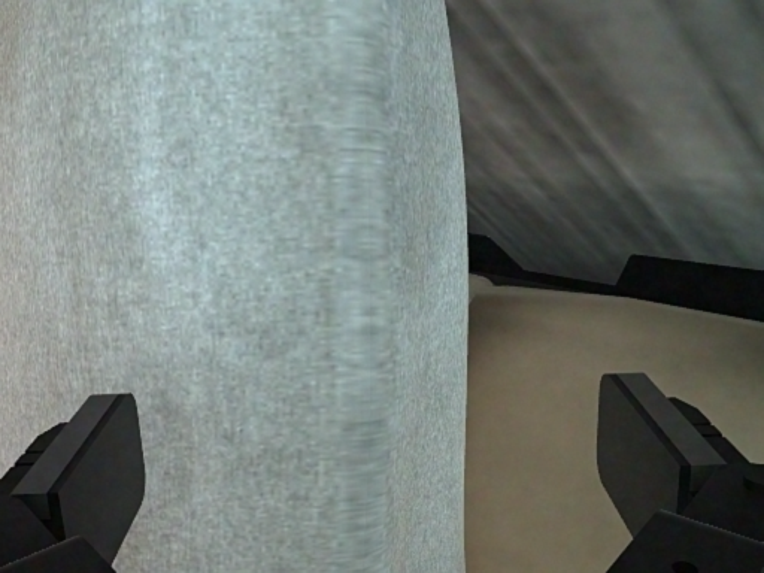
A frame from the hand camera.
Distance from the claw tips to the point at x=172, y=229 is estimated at 0.060 metres.
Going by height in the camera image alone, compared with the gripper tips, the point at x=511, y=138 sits higher.
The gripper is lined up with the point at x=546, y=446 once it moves 0.087 metres right and 0.112 metres down.
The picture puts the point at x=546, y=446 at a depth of 0.377 metres.
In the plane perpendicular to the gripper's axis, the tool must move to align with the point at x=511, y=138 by 0.078 metres right and 0.027 metres up.
